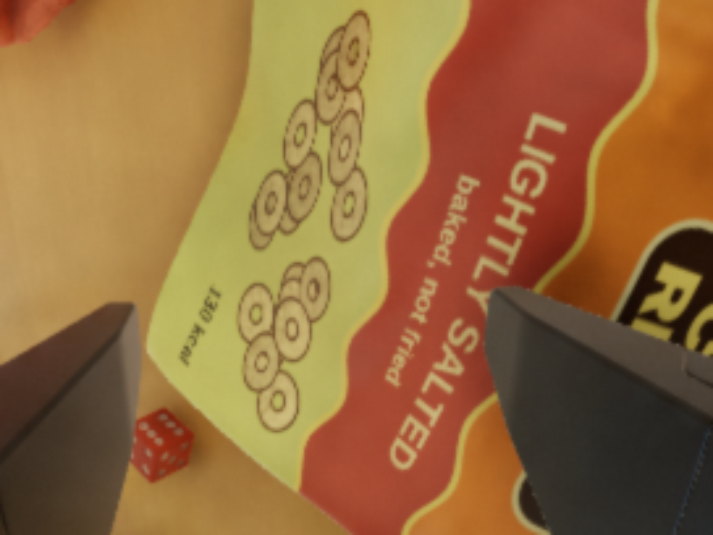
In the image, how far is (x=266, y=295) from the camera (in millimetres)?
154

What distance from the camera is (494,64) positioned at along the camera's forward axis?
106 millimetres

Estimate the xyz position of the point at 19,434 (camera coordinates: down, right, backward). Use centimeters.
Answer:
(1.5, -2.8, -6.0)

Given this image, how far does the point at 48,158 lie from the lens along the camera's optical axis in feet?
0.757

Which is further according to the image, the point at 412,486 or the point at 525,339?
the point at 412,486

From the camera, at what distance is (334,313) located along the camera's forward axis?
139 mm

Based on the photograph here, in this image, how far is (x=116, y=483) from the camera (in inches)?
3.50

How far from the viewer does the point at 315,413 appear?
0.148 m

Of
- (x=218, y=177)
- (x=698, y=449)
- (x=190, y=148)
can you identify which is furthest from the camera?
(x=190, y=148)

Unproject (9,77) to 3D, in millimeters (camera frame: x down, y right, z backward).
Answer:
(-63, -118, -235)

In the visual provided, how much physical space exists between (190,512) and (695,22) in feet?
0.670

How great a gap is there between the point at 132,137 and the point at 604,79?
0.449ft

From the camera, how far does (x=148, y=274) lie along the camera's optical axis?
21.1 centimetres

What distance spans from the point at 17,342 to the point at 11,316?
11 millimetres

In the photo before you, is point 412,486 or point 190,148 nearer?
point 412,486

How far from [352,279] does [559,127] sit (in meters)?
0.045

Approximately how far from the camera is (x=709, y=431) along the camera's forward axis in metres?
0.063
